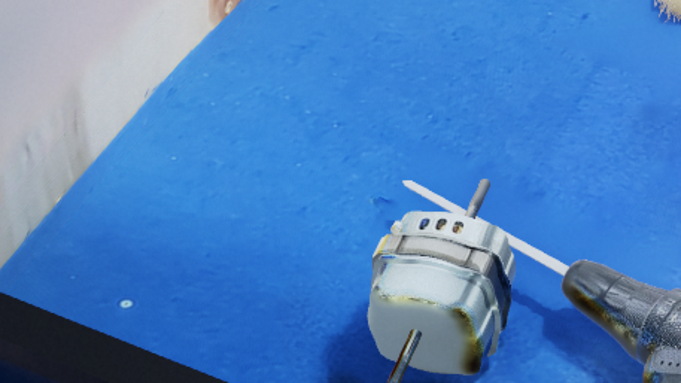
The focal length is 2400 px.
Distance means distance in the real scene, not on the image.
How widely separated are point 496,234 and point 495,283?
2.9 centimetres

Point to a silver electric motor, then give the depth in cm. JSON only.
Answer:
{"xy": [461, 295], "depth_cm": 133.1}

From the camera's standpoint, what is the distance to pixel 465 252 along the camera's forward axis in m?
1.35

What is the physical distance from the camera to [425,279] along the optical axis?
4.388 ft

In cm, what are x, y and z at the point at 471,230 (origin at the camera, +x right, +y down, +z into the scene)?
(7.5, 2.2, 136.3)

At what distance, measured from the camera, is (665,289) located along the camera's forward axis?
4.481ft

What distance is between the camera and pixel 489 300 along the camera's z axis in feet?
4.42

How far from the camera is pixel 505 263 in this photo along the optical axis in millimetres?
1369

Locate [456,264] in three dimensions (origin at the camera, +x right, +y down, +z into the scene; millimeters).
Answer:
(65, 41, 1342)

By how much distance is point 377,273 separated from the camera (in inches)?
53.39

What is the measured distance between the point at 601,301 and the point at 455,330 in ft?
0.29

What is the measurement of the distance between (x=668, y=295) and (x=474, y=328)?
0.11 m

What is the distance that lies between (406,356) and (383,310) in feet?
0.10

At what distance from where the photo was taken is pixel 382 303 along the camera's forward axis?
1.35 m

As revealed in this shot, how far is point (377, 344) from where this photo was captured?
4.522ft
